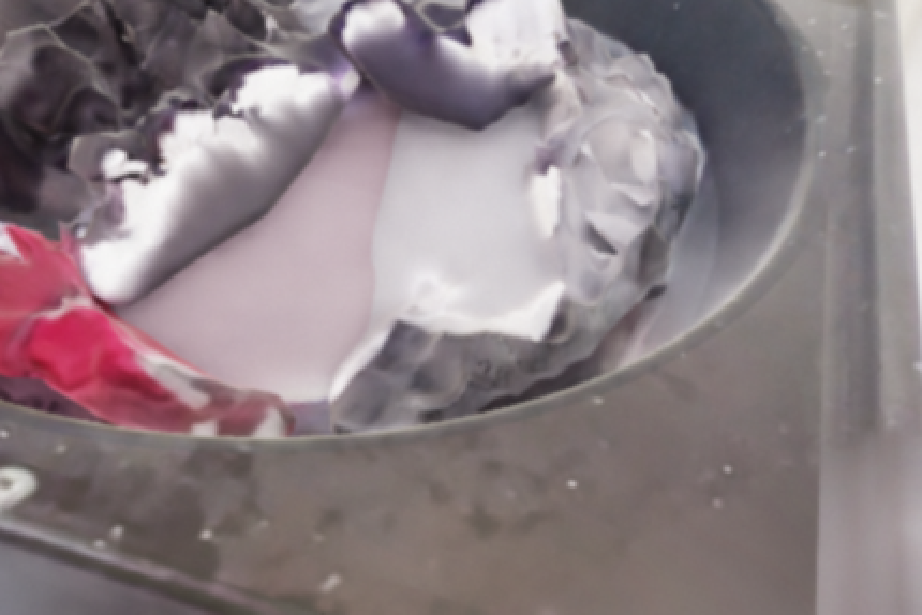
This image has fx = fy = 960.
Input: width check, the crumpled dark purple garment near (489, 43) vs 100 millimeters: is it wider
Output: No
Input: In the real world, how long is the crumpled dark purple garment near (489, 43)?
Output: In real life, the crumpled dark purple garment near (489, 43) is about 110 millimeters long.
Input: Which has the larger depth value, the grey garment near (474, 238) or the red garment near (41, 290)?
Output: Measured from the camera, the farther of the grey garment near (474, 238) and the red garment near (41, 290) is the grey garment.
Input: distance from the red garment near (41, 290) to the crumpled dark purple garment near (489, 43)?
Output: As the crow flies, the red garment near (41, 290) to the crumpled dark purple garment near (489, 43) is 223 millimeters.
